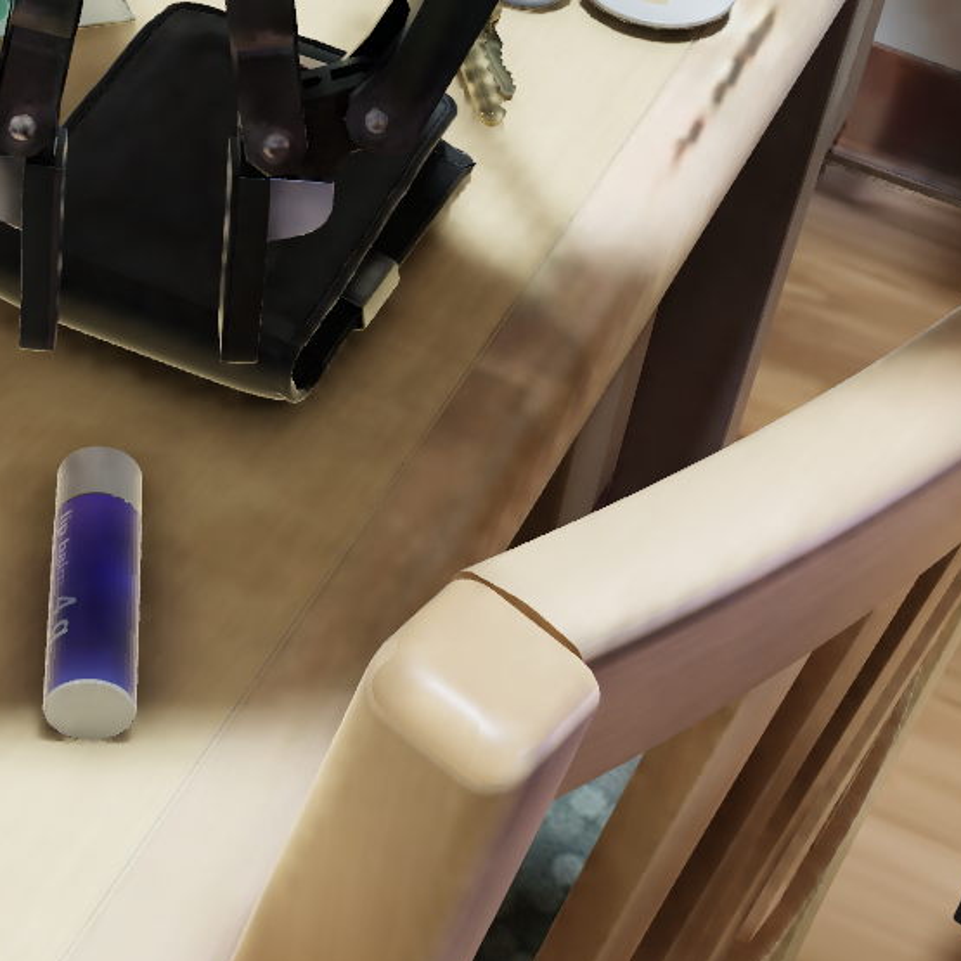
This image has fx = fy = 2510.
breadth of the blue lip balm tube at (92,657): 18 millimetres
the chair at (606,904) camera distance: 556 millimetres
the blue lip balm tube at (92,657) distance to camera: 486 millimetres
